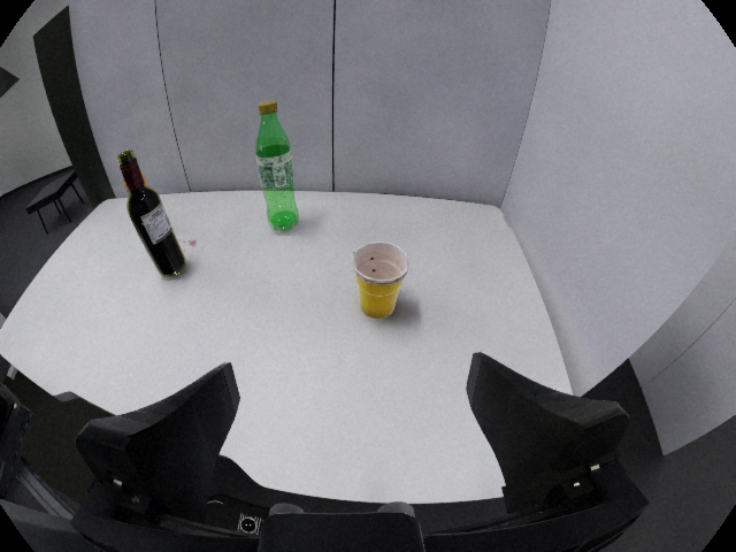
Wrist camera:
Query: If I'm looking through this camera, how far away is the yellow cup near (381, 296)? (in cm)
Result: 37.7 centimeters
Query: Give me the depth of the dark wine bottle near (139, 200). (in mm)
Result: 352 millimeters
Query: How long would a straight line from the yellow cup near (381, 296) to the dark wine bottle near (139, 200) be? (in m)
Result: 0.391 meters
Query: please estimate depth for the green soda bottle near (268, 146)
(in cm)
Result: 42.7 centimeters
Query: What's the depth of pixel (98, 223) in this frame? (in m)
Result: 0.597 meters
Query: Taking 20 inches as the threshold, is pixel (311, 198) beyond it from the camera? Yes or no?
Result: yes
